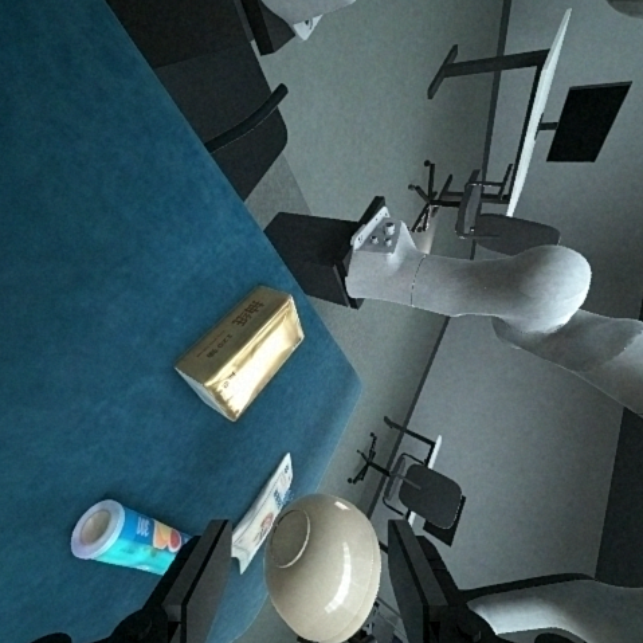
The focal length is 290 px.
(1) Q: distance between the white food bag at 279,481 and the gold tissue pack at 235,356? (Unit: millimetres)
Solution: roughly 425 mm
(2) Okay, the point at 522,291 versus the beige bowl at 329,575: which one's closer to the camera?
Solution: the beige bowl at 329,575
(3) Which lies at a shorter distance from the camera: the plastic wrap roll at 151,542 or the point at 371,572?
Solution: the point at 371,572
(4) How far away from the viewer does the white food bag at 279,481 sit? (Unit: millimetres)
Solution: roughly 640 mm
